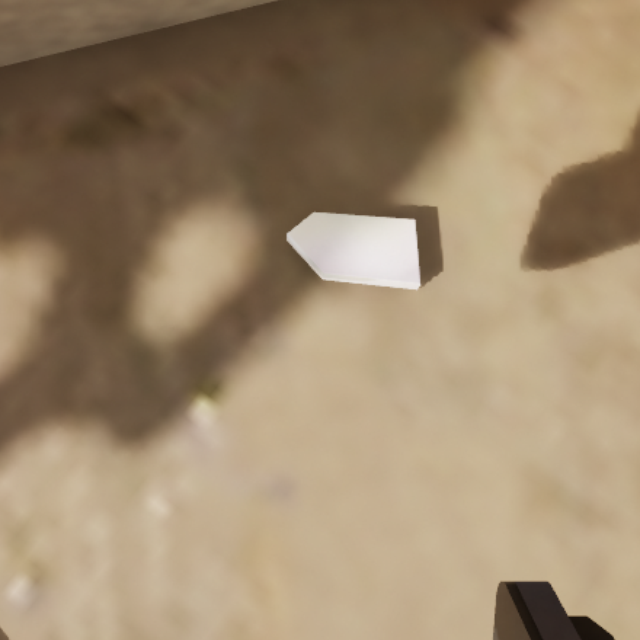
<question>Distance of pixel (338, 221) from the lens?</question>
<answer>272 mm.</answer>
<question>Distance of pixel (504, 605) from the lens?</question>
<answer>146 mm.</answer>
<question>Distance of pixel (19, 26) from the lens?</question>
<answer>262 mm.</answer>
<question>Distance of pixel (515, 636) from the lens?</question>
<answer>139 mm.</answer>
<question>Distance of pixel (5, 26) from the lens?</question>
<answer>260 mm.</answer>
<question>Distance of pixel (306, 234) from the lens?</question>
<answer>270 mm.</answer>
